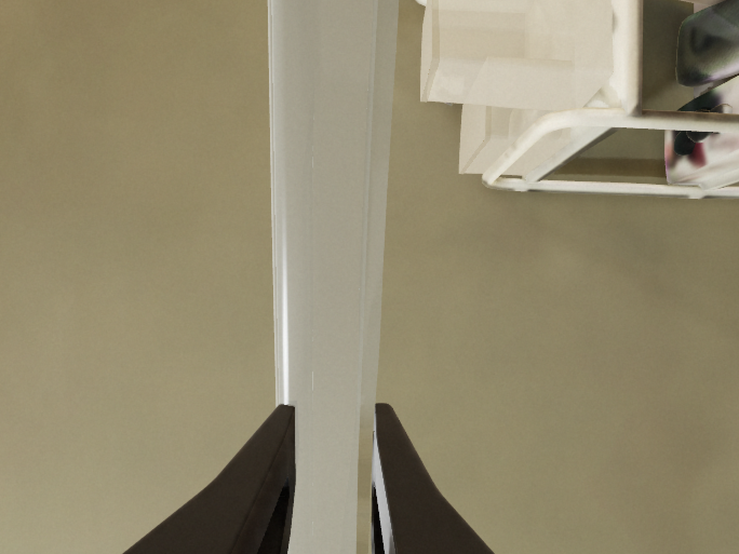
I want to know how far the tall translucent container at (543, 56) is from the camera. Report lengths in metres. Depth: 0.611 m.
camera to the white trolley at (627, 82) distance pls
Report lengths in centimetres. Maybe 58.4 cm.
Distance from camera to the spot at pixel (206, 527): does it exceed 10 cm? Nope.
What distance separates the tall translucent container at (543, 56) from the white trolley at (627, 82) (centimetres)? It comes to 9.3 cm.
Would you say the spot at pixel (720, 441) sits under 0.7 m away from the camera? Nope.
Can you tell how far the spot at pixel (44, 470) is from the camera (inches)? 36.8 in from the camera.
